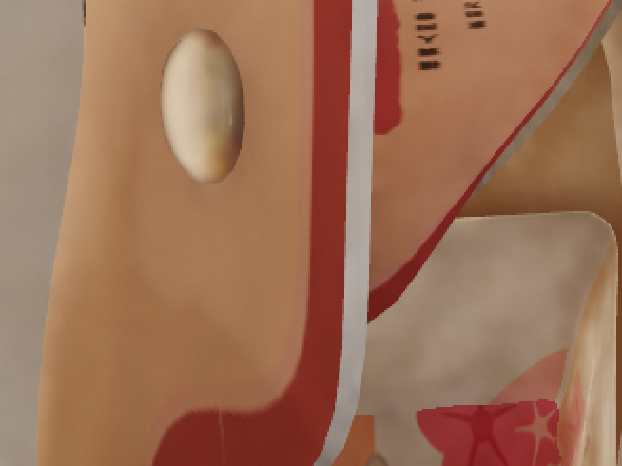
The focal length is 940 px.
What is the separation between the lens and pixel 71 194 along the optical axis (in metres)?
0.10

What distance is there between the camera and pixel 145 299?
8.3cm

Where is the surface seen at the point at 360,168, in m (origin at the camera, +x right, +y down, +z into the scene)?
(0.003, -0.004, 0.052)

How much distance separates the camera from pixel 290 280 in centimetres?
6.1

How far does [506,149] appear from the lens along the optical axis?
115 mm

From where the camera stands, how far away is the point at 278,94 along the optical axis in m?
0.06

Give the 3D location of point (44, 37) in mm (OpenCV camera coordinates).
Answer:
(-54, -40, 193)

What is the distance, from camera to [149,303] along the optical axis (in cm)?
8.2

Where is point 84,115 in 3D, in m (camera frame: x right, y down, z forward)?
(-0.023, -0.012, 0.096)

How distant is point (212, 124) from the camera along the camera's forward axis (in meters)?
0.07

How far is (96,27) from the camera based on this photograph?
86 mm

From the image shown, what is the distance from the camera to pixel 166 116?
0.07 meters

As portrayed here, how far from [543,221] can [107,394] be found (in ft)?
0.37
